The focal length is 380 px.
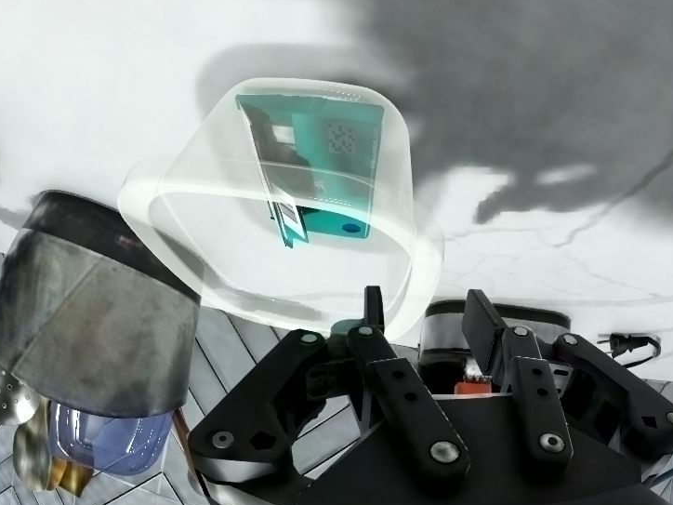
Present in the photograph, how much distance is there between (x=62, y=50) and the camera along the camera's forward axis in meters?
0.13

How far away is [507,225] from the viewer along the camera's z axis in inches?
7.70

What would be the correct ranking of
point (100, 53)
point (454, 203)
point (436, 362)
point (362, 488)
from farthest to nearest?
point (436, 362) > point (454, 203) > point (100, 53) > point (362, 488)

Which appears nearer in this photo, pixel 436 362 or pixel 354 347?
pixel 354 347

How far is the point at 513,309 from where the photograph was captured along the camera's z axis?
11.78 inches

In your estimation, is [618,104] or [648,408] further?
[618,104]

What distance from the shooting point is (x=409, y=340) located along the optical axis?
0.49m

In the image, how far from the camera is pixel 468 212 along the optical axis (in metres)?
0.19

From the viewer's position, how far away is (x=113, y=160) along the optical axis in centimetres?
20.9

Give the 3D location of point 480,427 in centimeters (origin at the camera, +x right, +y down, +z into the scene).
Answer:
(3.5, 4.2, 8.1)

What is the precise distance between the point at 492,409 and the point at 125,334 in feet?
0.89

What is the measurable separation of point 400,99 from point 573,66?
0.07 m

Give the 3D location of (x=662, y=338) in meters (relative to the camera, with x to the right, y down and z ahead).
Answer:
(0.360, 0.088, 0.301)

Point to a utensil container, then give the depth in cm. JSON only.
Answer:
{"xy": [43, 324], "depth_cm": 21.9}

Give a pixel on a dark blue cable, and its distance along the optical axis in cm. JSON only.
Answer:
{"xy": [657, 481], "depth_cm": 24.6}

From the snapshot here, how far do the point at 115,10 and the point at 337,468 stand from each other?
16.8 centimetres

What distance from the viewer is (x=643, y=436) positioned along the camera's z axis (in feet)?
0.22

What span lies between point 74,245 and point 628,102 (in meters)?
0.34

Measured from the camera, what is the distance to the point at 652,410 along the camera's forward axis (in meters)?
0.07
